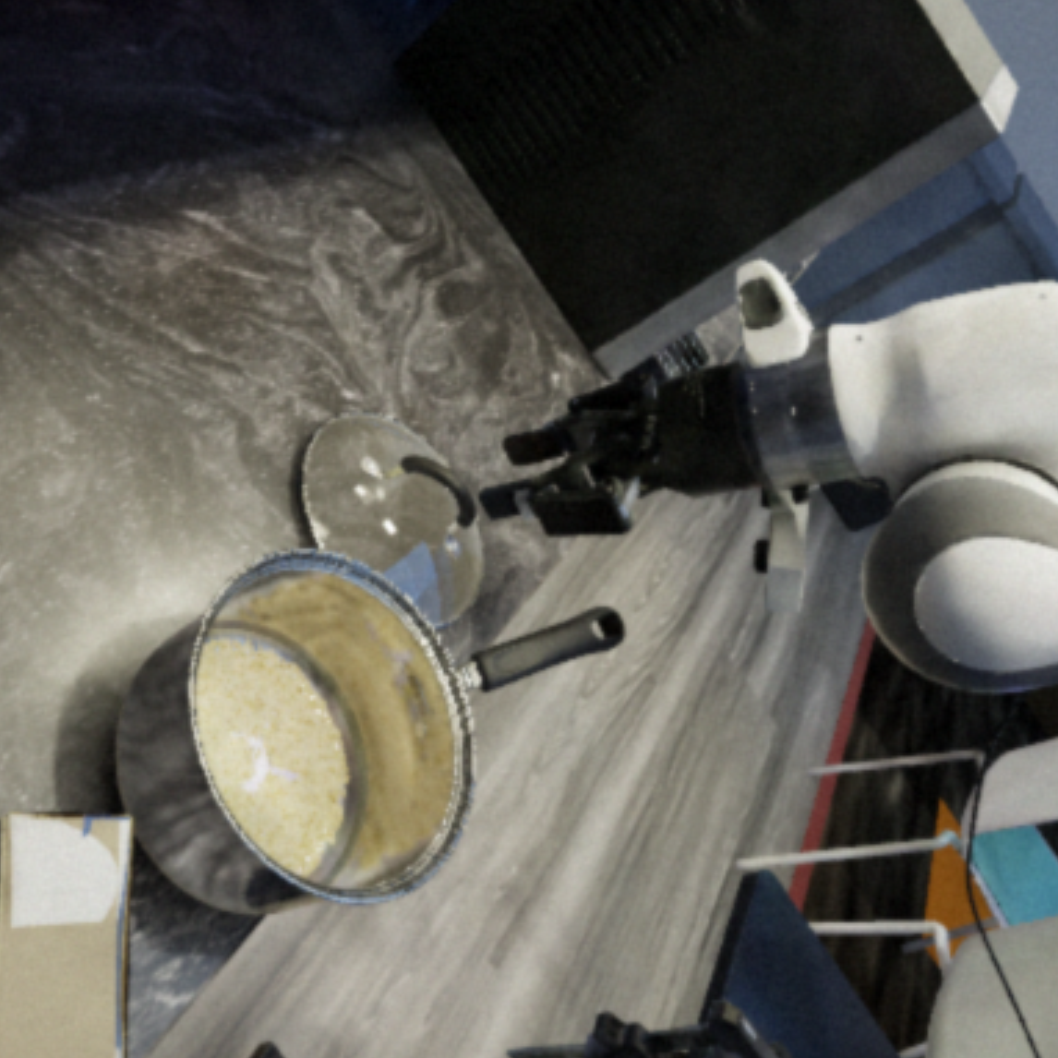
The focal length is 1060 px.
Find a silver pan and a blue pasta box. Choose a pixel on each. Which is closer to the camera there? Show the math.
Silver pan: at (402, 799), depth ≈ 58.6 cm
Blue pasta box: at (4, 926), depth ≈ 34.2 cm
Depths: 34.2 < 58.6
Answer: blue pasta box
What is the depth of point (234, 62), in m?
0.868
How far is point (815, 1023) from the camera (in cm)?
88.2
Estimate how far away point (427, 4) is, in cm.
117.7
